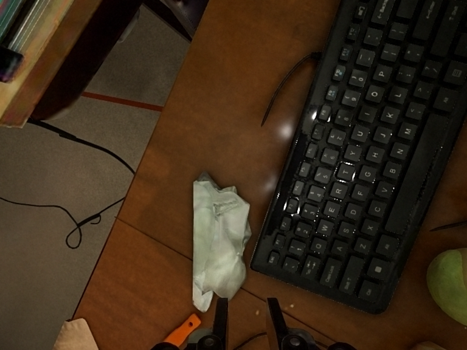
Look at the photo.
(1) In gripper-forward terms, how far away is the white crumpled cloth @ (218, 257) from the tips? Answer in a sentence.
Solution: Ignoring sideways offset, the white crumpled cloth is ahead of the fingertips along the gripper's axis by 12.6 cm.
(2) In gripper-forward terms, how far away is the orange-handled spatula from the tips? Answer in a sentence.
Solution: Ignoring sideways offset, the orange-handled spatula is ahead of the fingertips along the gripper's axis by 13.3 cm.
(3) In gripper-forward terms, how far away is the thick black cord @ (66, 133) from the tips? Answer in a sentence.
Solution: Ignoring sideways offset, the thick black cord @ (66, 133) is ahead of the fingertips along the gripper's axis by 29.0 cm.
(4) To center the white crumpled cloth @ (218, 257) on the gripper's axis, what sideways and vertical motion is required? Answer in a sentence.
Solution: The alignment correction needed for the white crumpled cloth @ (218, 257) in the gripper's frame is 2.6 cm left and 1.3 cm down.
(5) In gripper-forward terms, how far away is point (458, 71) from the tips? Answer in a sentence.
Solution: Ignoring sideways offset, point (458, 71) is ahead of the fingertips along the gripper's axis by 7.1 cm.
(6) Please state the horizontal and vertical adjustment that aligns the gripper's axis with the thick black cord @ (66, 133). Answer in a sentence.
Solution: The alignment correction needed for the thick black cord @ (66, 133) in the end effector's frame is 30.1 cm left and 14.5 cm up.
